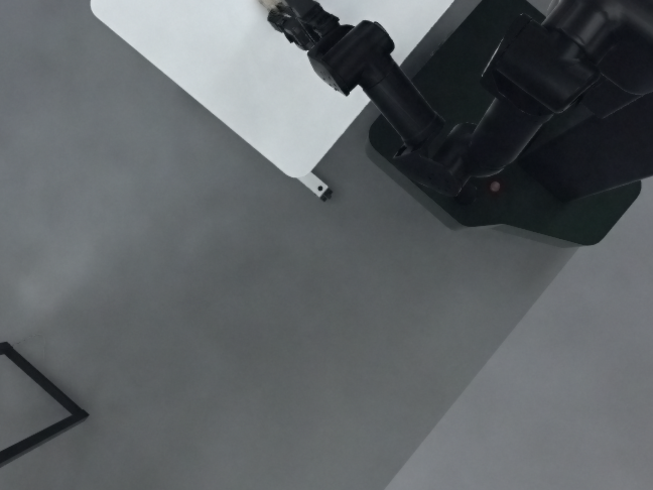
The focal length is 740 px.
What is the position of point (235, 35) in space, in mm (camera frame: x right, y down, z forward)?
(-195, -448, 1584)

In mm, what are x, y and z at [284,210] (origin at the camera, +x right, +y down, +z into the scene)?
(-132, -111, 2356)

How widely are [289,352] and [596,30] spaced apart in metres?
1.543

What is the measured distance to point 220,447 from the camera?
2.321 metres

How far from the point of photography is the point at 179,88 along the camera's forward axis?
7.795 feet

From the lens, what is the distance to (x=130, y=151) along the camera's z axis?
7.763ft

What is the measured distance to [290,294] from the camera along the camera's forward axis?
2.343 metres

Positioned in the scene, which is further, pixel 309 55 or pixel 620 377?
pixel 620 377

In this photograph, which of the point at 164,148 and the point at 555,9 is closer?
the point at 555,9

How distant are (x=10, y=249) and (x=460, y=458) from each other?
1547 mm

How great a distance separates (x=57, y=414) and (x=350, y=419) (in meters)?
0.901

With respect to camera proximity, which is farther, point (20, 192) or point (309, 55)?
point (20, 192)

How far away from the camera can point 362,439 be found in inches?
91.39

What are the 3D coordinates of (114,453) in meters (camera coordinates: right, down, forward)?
(-0.651, 0.639, 2.321)

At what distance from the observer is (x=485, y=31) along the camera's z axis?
2.053m

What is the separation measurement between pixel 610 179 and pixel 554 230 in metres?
0.391

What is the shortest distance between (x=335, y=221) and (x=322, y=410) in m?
0.593

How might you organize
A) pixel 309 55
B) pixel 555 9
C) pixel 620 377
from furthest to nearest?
pixel 620 377 > pixel 309 55 > pixel 555 9

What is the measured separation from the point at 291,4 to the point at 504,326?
1.370 meters

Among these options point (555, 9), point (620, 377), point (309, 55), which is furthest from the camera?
point (620, 377)

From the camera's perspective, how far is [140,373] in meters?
2.332

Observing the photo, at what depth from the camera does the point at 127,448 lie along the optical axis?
91.39 inches

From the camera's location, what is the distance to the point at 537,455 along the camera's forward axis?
7.605 feet
